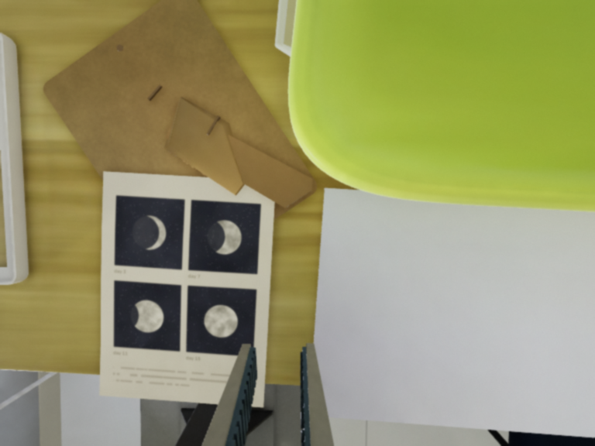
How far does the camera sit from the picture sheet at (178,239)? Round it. 0.21 m
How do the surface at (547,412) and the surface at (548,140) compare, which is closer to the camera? the surface at (548,140)
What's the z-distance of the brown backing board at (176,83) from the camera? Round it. 0.21 m
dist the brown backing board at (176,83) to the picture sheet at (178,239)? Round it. 0.14 m
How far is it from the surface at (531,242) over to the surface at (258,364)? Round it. 0.27 m
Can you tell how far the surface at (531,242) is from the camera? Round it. 0.21 m
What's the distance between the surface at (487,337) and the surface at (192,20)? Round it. 0.38 m
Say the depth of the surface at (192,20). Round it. 0.21 m
